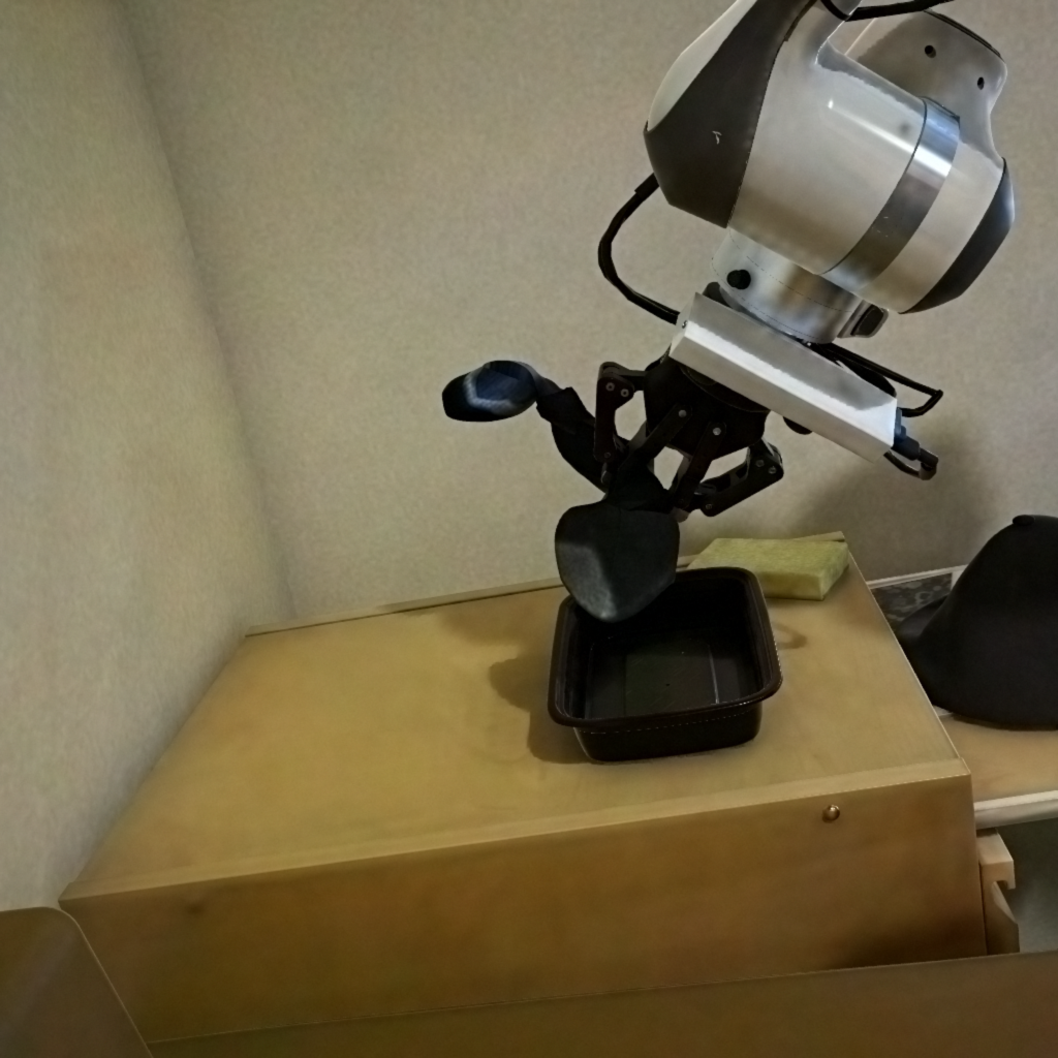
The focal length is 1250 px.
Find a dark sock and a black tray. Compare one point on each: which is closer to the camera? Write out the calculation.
Dark sock: at (636, 532), depth ≈ 76.8 cm
Black tray: at (631, 671), depth ≈ 90.5 cm
Depths: 76.8 < 90.5
Answer: dark sock
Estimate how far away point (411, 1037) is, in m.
0.66
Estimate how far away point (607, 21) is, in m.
1.03
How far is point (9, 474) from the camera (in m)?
0.79
